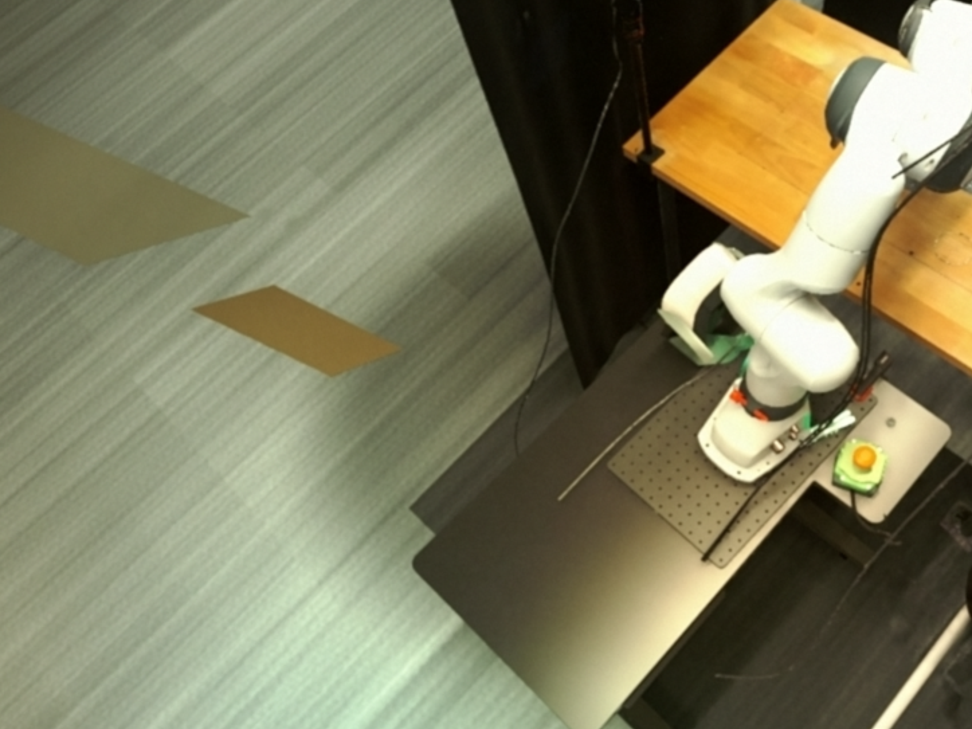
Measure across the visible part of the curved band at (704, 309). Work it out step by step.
Real size ~ 20.0 cm
Opposite edges: (698, 256), (710, 363)
Apparent size = sqrt((710 - 698)**2 + (363 - 256)**2) = 108 px
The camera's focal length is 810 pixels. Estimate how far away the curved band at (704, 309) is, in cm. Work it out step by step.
Depth = focal length * real size / apparent size = 810 * 20.0 / 108 = 150.0 cm
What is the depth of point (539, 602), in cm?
151.7
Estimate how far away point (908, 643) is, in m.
2.19
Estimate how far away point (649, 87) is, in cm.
191.3
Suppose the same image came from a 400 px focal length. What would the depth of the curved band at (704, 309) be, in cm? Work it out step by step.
Depth = focal length * real size / apparent size = 400 * 20.0 / 108 = 74.1 cm
